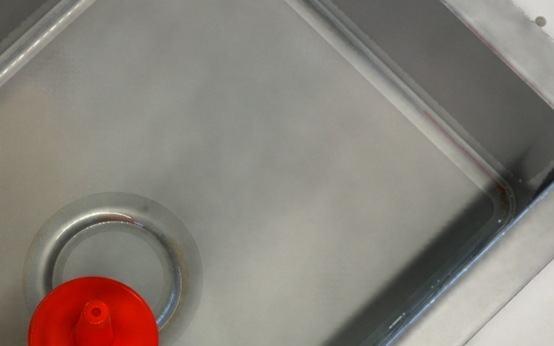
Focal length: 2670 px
Pixel column 471, row 236 lies at roughly 31.9 in from the camera.
The vector from pixel column 39, row 283 to pixel column 471, row 236 has a length of 5.2 in.
The Euclidean distance from pixel column 172, row 266 to pixel column 231, row 110 measures 2.1 in.
